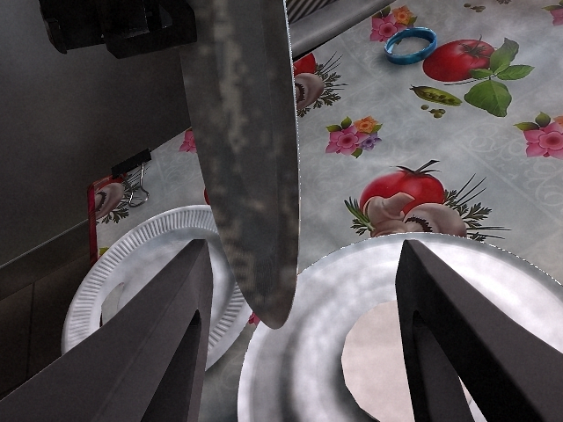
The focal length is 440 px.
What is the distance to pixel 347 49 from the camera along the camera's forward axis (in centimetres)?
51.8

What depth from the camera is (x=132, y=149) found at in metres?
1.42

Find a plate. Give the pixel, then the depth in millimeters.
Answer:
[253, 104], 153 millimeters

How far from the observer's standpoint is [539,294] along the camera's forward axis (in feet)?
0.74

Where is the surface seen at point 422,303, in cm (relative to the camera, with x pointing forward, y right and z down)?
(8.0, 2.6, 1.7)

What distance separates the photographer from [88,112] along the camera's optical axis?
1.30 meters

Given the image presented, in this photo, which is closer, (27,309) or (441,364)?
(441,364)

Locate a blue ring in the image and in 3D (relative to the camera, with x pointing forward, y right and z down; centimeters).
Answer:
(423, 33), at (49.2, 16.0, -19.9)

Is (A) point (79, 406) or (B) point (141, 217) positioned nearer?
(A) point (79, 406)

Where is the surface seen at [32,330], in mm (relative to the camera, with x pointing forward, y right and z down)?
(1440, -800, 384)

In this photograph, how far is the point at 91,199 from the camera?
1.703 ft

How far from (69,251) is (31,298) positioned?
0.670 feet

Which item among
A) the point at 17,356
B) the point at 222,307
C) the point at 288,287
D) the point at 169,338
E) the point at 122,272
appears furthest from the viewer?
the point at 17,356

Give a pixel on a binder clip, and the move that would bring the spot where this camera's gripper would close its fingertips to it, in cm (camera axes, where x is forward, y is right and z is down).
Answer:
(147, 156), offset (43.2, -16.5, -7.6)

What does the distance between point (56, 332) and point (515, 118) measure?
4.726 feet

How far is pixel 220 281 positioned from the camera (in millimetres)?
366

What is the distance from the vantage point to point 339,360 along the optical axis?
0.23m

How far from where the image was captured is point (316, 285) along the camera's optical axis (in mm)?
273

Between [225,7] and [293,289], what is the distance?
0.11 m

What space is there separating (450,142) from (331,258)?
172 millimetres
